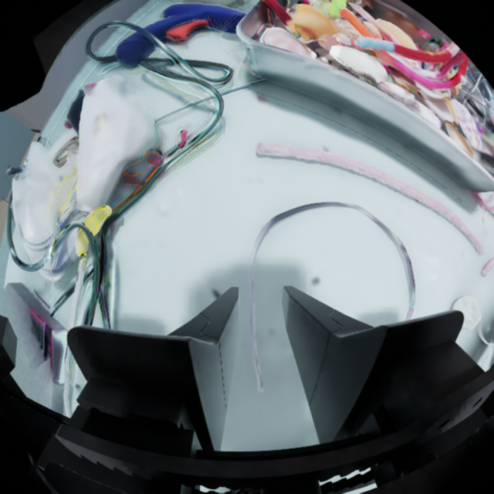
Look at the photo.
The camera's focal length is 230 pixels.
<question>What's the left-right, up-down, front-back correction to get the jaws on the thin curved strand at (273, 221)?
[A] 9 mm to the right, then 31 mm up, then 31 mm forward
[B] 9 mm to the right, then 31 mm down, then 31 mm forward</question>
<answer>A</answer>
<question>Hand frame: the long curved tube at (379, 46)'s up/down offset from the tool axis?
[A] 177 mm down
[B] 177 mm up</question>
<answer>B</answer>
<question>How far must I translate sideways so my jaws align with the long curved tube at (379, 46)?
[A] 101 mm to the right
[B] 101 mm to the left</question>
<answer>A</answer>
<question>Does reaching the dark looped cord at (95, 254) mean moving the hand left or right?
[A] left
[B] right</question>
<answer>A</answer>
<question>Should you shift left or right to be lined up with the orange shell at (302, 13)?
[A] left
[B] right</question>
<answer>B</answer>
<question>How far does the TCP still need to travel forward to reach the level of the spot at pixel (295, 21)?
[A] 63 mm
[B] 114 mm
[C] 35 mm
[D] 19 mm</question>
<answer>A</answer>
<question>what's the in-plane offset to the spot at pixel (197, 10) from the tool tip's line
[A] 52 mm to the right, then 234 mm up
[B] 52 mm to the left, then 234 mm up
[C] 52 mm to the right, then 234 mm down
[D] 52 mm to the left, then 234 mm down</question>
<answer>B</answer>
